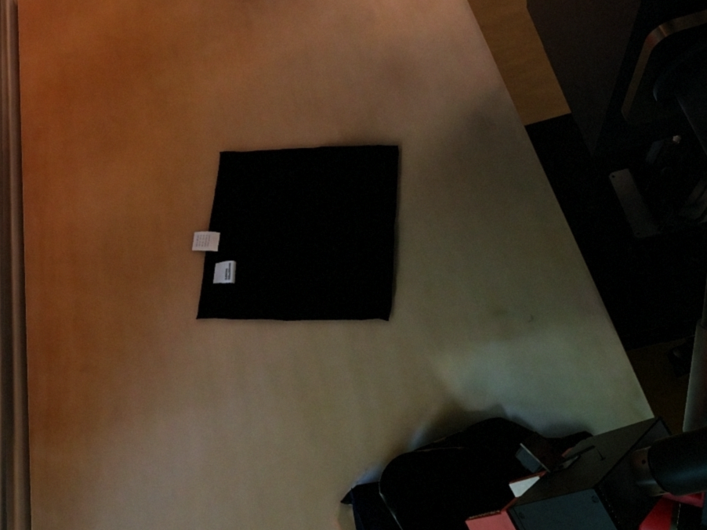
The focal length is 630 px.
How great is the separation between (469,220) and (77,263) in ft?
2.237

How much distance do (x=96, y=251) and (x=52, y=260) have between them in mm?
85

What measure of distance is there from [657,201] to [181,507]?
43.60 inches

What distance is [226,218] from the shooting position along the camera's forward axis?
1.072 metres

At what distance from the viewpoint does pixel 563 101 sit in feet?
6.208

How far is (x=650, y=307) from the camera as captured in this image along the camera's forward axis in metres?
1.318

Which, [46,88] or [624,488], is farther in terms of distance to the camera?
[46,88]

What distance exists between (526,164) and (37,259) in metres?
0.865

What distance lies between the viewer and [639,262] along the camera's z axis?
4.454ft

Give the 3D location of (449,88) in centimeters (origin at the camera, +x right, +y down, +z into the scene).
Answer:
(16.7, -30.9, 109.6)

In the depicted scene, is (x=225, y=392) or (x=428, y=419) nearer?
(x=428, y=419)

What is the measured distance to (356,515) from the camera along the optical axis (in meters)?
0.822

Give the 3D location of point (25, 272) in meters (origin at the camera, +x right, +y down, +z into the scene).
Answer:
(-0.585, 0.014, 1.112)

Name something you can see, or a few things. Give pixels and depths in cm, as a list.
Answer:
- black towel [266,223]: 105.6 cm

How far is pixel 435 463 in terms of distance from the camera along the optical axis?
806mm

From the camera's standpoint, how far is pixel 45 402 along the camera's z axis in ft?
3.312

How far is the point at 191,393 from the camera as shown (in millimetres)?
970

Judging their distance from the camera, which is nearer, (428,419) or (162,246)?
(428,419)
